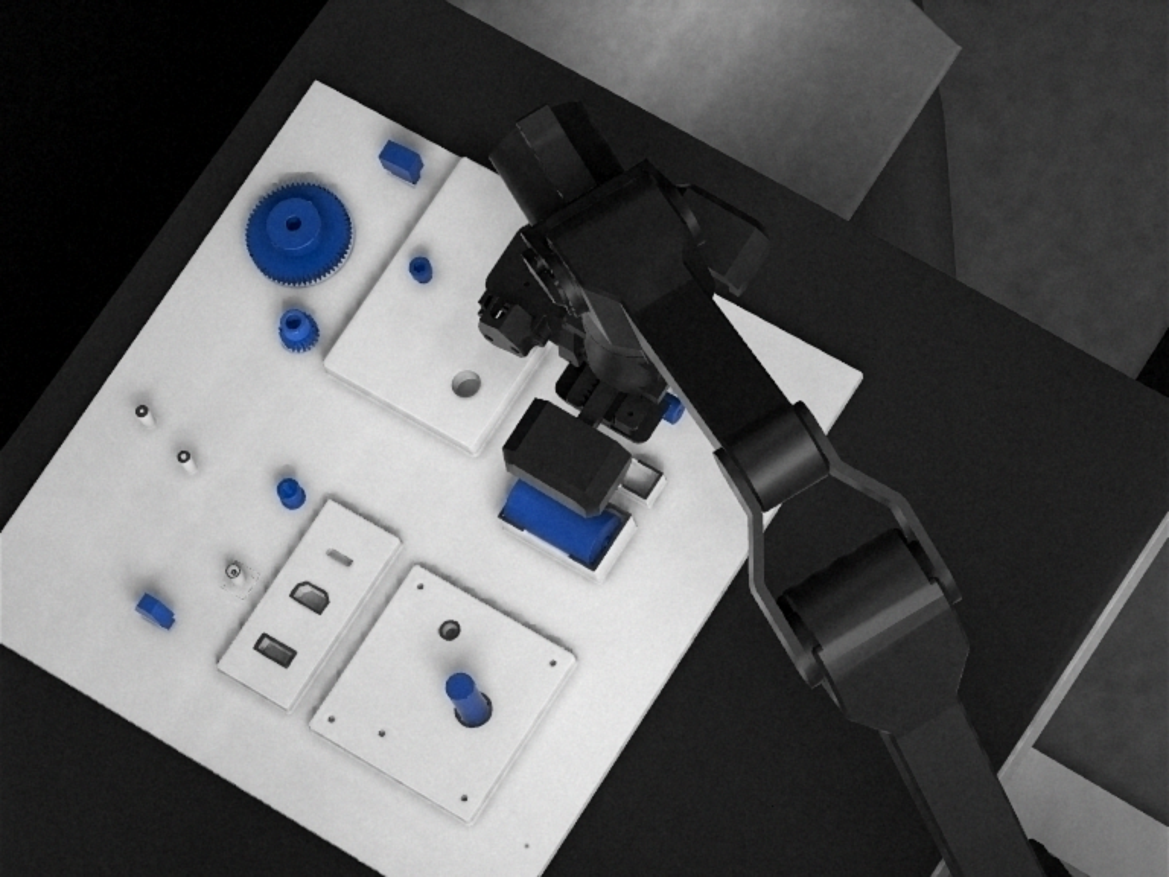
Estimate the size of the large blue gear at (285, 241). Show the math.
True span ≈ 6.2 cm
Opposite edges: (254, 263), (342, 204)
Apparent span = √((342 − 254)² + (263 − 204)²) = 106 px
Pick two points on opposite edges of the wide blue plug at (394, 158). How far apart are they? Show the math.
True span ≈ 2.6 cm
Opposite edges: (380, 151), (419, 171)
Apparent span = √((419 − 380)² + (171 − 151)²) = 44 px
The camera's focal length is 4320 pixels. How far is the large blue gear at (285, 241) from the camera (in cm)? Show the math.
Distance = focal length × true span ÷ apparent span = 4320 × 6.2 ÷ 106 = 252.7 cm
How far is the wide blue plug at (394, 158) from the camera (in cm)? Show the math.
Distance = focal length × true span ÷ apparent span = 4320 × 2.6 ÷ 44 = 255.3 cm
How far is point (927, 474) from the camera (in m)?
2.423
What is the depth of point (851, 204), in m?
2.709
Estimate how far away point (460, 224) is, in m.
2.502
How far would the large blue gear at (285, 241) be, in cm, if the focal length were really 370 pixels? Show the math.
Distance = focal length × true span ÷ apparent span = 370 × 6.2 ÷ 106 = 21.6 cm
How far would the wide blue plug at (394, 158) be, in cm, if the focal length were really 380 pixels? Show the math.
Distance = focal length × true span ÷ apparent span = 380 × 2.6 ÷ 44 = 22.5 cm
